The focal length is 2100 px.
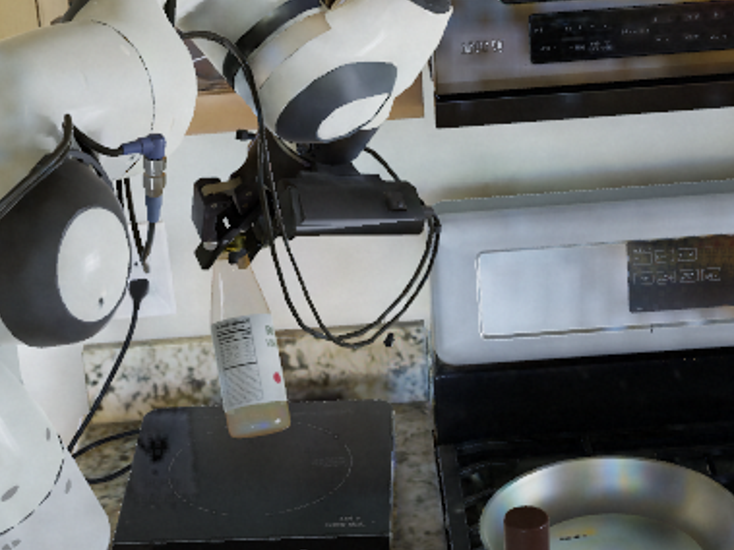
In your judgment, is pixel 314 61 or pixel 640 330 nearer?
pixel 314 61

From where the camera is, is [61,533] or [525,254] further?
[525,254]

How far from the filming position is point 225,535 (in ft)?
7.173

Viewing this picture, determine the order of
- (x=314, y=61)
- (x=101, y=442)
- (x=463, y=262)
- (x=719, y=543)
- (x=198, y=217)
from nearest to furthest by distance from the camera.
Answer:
(x=314, y=61)
(x=198, y=217)
(x=719, y=543)
(x=463, y=262)
(x=101, y=442)

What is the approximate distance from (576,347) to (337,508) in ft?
1.124

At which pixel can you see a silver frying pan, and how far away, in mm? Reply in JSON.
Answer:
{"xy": [607, 545], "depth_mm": 2184}

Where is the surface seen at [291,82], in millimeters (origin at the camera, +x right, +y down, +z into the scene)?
(-56, -143, 1558)

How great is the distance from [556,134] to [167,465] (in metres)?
0.588

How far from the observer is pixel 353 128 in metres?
1.626

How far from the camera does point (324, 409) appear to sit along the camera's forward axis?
2416mm

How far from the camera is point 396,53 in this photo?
161.1 centimetres

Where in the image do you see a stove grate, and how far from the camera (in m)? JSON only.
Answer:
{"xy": [452, 481], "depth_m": 2.338}

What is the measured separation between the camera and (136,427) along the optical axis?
8.320ft

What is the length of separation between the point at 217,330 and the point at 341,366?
0.729 meters

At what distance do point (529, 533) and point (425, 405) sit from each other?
1.312 m

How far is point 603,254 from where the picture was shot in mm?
2339

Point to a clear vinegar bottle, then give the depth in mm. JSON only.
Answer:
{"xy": [248, 365], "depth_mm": 1795}

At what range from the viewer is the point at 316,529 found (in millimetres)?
2186

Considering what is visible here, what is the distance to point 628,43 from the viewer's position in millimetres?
1958

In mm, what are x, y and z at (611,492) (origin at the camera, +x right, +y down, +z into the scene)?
(259, 232, 2252)
